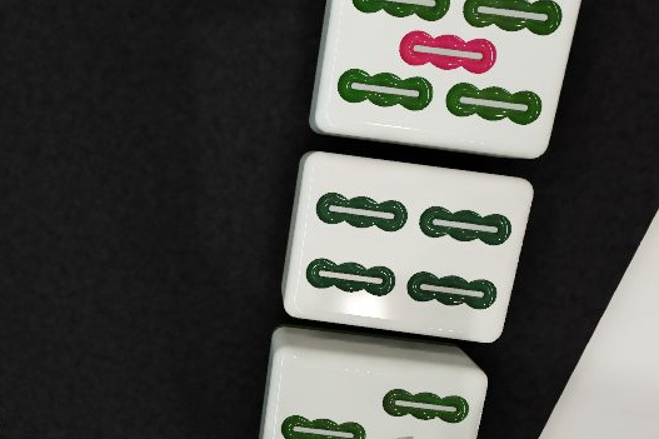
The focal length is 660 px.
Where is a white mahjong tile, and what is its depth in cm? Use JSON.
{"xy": [374, 223], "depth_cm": 12.7}
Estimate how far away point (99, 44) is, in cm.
14.3
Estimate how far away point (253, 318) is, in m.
0.155
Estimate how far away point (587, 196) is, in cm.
14.6
